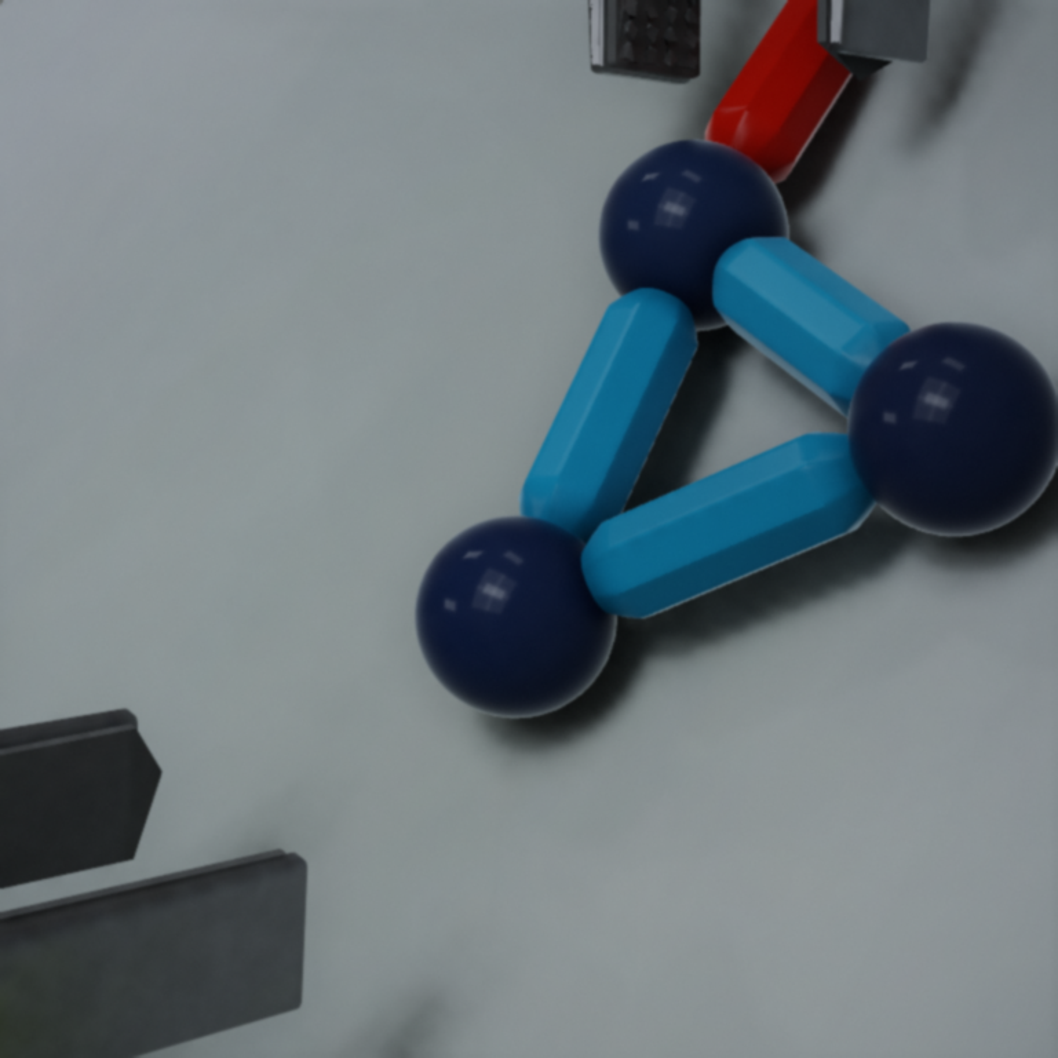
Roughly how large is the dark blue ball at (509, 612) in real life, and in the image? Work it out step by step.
True span ≈ 3.3 cm
Endpoints: (472, 524), (551, 710)
Span in pixels = sqrt((551 - 472)^2 + (710 - 524)^2) = 202 px
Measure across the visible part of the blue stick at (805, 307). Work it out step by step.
True span ≈ 1.8 cm
Endpoints: (768, 358), (832, 271)
Span in pixels = sqrt((832 - 768)^2 + (358 - 271)^2) = 108 px
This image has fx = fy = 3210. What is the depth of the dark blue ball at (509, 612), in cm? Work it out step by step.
Distance = focal length * true span / span in pixels = 3210 * 3.3 / 202 = 52.4 cm
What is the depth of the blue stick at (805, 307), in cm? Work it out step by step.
Distance = focal length * true span / span in pixels = 3210 * 1.8 / 108 = 53.5 cm
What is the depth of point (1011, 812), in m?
0.481
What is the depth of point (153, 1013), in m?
0.476
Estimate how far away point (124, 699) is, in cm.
61.3
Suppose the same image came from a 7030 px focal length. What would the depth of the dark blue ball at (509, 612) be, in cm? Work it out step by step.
Distance = focal length * true span / span in pixels = 7030 * 3.3 / 202 = 114.8 cm
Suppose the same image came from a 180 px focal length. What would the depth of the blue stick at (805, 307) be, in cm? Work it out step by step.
Distance = focal length * true span / span in pixels = 180 * 1.8 / 108 = 3.0 cm
